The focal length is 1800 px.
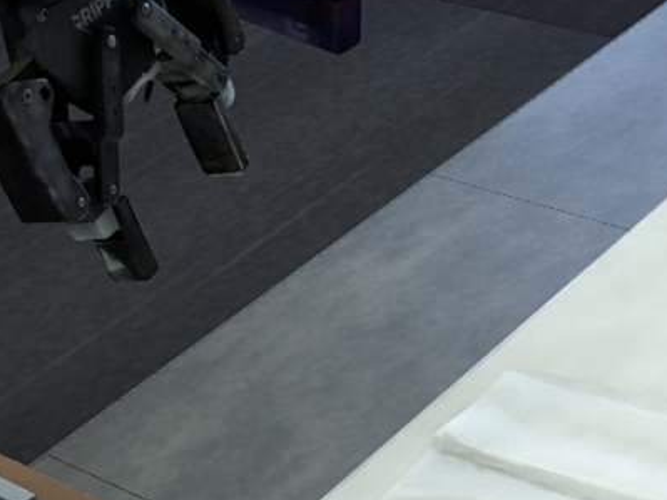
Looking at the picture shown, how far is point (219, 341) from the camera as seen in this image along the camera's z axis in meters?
2.727

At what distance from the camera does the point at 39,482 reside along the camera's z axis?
4.109 ft

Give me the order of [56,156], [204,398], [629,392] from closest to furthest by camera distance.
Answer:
[56,156] < [629,392] < [204,398]

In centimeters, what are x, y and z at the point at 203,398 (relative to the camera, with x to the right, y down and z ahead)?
(-18.9, 21.5, 260.3)

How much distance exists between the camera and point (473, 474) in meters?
1.005

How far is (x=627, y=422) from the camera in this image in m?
1.030

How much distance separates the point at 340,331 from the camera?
8.909ft

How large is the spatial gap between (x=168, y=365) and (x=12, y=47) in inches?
79.51

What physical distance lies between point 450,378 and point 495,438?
156.0 cm

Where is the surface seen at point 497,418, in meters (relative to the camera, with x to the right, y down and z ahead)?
(0.096, 0.099, 1.046)

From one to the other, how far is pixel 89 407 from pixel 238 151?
1900mm

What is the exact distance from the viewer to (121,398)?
8.606ft

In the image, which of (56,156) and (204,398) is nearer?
(56,156)

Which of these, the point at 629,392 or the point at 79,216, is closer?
the point at 79,216

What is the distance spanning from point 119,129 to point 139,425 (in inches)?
74.70

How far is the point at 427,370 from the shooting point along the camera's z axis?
2.604 meters

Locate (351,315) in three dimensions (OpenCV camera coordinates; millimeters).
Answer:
(28, 100, 2752)

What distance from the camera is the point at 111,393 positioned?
2650 millimetres

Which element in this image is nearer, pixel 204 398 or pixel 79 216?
pixel 79 216

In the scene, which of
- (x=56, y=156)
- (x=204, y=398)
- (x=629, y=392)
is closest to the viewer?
(x=56, y=156)

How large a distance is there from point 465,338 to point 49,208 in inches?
79.15

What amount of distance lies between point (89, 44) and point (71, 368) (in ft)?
6.767

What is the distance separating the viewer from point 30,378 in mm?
2707
